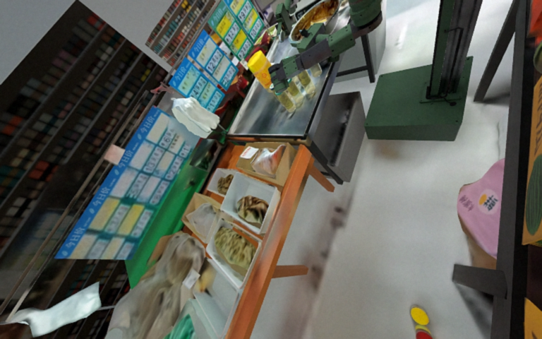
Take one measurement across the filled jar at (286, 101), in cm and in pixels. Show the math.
Physical span ≈ 13.8 cm
Opposite edges: (281, 93), (293, 110)
Apparent span = √((293 − 281)² + (110 − 93)²) = 21 px
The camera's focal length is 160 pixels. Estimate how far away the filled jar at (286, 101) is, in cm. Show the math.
Depth = focal length × physical span / apparent span = 160 × 13.8 / 21 = 105.1 cm
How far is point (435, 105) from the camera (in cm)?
105.5
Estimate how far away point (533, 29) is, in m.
0.515
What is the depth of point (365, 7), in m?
0.522
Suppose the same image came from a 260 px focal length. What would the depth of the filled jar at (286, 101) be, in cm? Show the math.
Depth = focal length × physical span / apparent span = 260 × 13.8 / 21 = 170.9 cm
